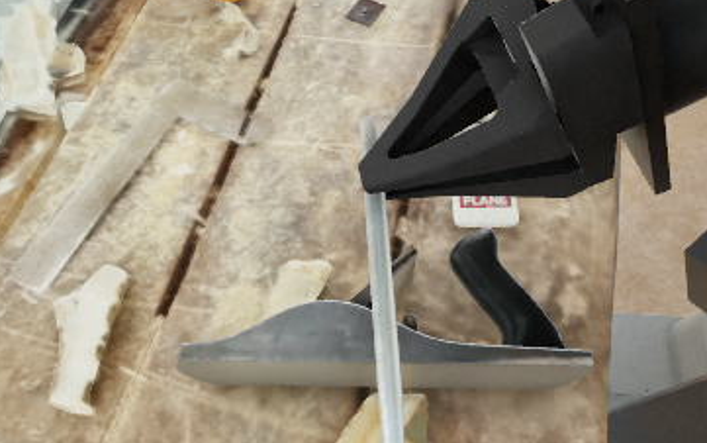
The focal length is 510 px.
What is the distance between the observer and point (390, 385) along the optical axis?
6.49 inches

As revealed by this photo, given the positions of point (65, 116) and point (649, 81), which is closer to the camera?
point (649, 81)

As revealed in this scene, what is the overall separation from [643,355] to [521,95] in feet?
3.08

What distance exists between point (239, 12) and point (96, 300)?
0.27 metres

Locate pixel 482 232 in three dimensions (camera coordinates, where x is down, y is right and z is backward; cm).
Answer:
(0.8, 7.8, -30.4)

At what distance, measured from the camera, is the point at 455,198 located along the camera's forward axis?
358mm

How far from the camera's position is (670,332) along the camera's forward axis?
36.47 inches

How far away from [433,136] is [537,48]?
76mm

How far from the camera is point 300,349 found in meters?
0.25

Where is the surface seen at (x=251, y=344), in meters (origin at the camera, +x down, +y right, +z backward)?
(0.063, -0.051, -0.255)

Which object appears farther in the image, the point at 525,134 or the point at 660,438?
the point at 660,438

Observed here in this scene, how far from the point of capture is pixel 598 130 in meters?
0.16

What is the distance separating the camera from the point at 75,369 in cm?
30.3

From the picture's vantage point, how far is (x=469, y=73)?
0.639 feet

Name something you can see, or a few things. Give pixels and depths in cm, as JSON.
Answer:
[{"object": "wood shaving", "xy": [28, 38], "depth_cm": 45.4}, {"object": "thin steel rod", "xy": [378, 218], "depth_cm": 19.6}]

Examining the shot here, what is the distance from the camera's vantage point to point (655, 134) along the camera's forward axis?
16.5cm

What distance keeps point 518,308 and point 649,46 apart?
17.3 cm
